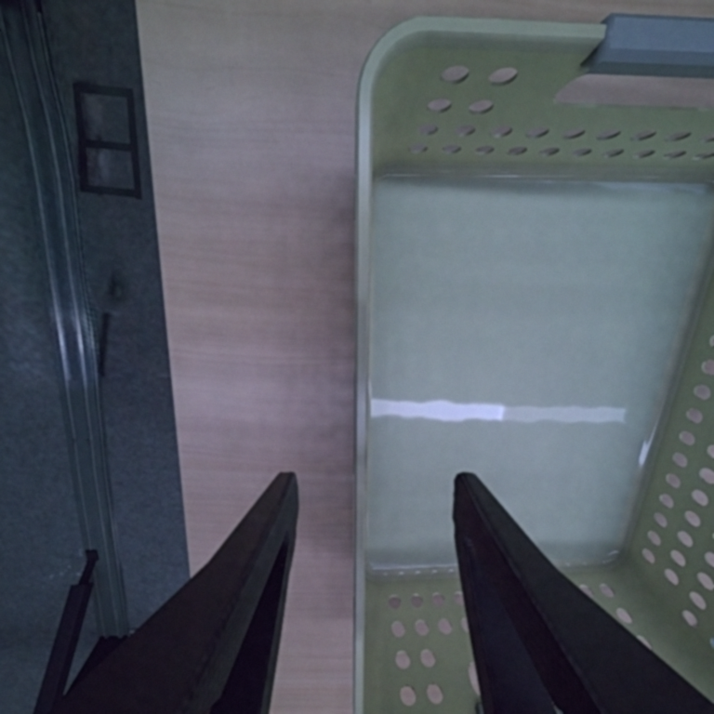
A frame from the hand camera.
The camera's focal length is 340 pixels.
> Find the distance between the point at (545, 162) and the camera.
6.4 inches
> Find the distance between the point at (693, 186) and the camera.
7.0 inches
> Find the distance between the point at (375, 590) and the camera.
9.1 inches
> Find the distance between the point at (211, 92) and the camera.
6.1 inches
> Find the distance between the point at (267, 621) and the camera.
3.0 inches
